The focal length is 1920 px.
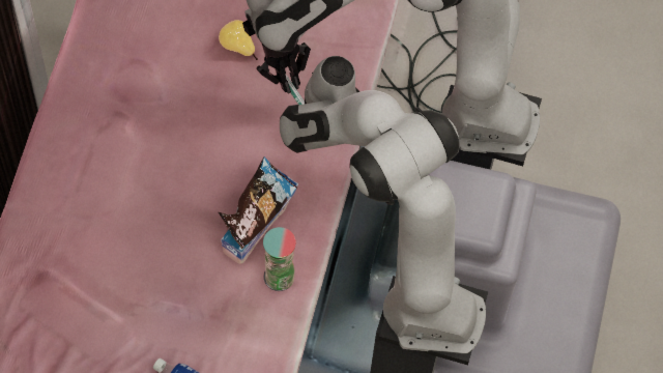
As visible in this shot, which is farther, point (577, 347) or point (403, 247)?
point (577, 347)

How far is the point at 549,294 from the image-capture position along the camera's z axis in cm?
465.8

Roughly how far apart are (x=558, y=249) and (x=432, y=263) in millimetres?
991

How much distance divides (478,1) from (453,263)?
530 millimetres

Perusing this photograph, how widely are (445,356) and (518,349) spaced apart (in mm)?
477

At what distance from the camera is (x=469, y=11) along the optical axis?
3894mm

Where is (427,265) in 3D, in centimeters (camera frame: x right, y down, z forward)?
(19.0, 15.7, 378.8)

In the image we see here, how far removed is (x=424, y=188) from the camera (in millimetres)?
3628

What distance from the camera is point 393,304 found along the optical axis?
13.522ft

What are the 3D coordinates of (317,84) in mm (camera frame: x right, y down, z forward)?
(-29, -212, 3980)

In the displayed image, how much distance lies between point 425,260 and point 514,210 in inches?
25.45

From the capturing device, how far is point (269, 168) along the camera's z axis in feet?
13.78

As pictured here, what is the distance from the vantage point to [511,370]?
457.5 cm

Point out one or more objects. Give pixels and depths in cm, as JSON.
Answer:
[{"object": "yellow pear", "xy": [238, 39], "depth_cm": 442.4}]

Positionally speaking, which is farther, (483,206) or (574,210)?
(574,210)

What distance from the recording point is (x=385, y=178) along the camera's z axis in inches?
141.20

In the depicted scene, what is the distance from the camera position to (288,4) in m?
4.04

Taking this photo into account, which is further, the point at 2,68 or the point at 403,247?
the point at 2,68
